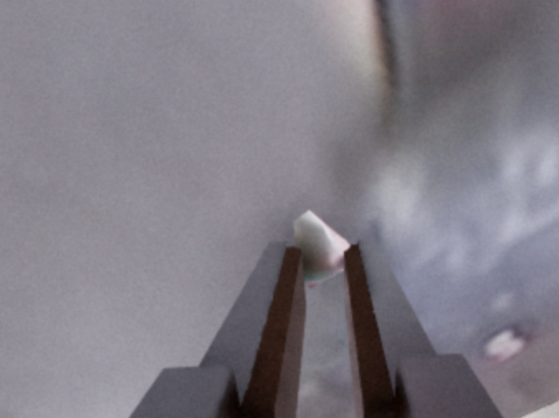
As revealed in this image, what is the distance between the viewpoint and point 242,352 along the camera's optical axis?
0.136 feet

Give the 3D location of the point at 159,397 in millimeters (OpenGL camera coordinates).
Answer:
(-9, -15, -29)

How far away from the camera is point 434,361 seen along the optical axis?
0.028 meters

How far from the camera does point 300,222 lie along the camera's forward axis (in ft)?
0.237

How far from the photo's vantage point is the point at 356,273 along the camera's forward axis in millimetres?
61

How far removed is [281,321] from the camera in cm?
4.8

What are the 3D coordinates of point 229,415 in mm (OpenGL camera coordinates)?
(-4, -18, -29)

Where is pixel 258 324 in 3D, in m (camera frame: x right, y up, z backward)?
(-0.002, -0.016, -0.047)

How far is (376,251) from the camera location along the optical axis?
0.068m

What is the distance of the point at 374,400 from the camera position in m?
0.032

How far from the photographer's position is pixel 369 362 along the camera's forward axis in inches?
1.47

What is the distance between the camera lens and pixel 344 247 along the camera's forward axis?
7.2 centimetres
